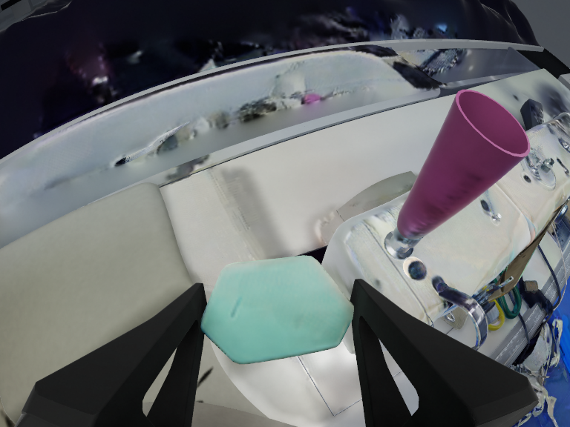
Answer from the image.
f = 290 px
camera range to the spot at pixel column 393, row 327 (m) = 0.071
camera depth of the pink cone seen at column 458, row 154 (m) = 0.095
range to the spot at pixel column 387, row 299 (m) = 0.087
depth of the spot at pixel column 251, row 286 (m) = 0.105
